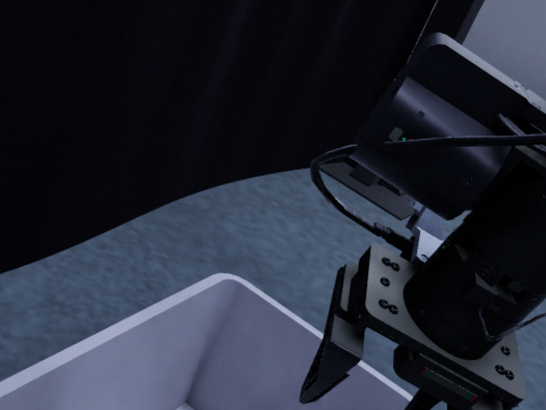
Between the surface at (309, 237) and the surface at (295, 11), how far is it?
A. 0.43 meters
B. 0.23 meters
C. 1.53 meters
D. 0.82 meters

A

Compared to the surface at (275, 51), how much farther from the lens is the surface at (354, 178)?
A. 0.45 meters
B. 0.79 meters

A

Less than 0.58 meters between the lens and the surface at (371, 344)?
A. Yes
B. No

B

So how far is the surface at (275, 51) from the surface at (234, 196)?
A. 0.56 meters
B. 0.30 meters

B

